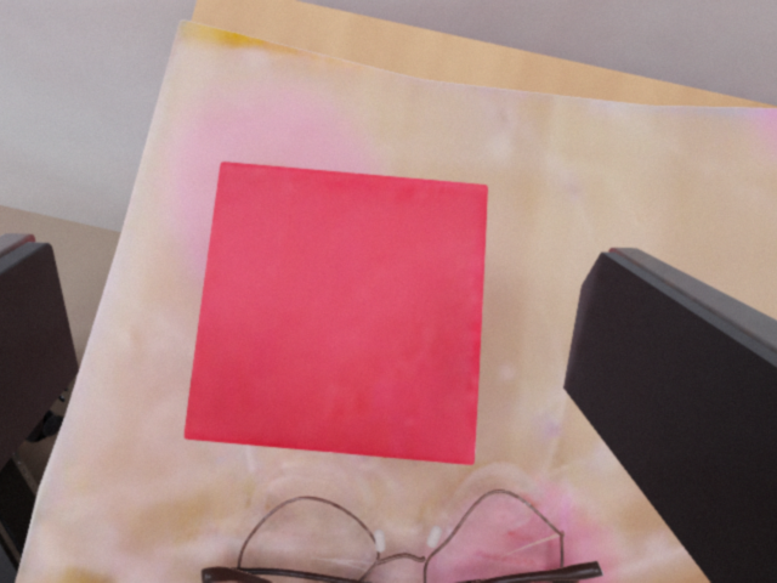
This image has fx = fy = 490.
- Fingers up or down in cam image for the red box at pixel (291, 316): down
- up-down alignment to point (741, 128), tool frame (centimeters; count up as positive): 1.1
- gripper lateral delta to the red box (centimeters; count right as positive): -0.7
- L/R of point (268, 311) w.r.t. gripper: left
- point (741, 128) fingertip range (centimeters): 24.9
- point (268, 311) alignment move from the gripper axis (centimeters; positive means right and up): [-1.2, -1.6]
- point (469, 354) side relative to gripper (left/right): right
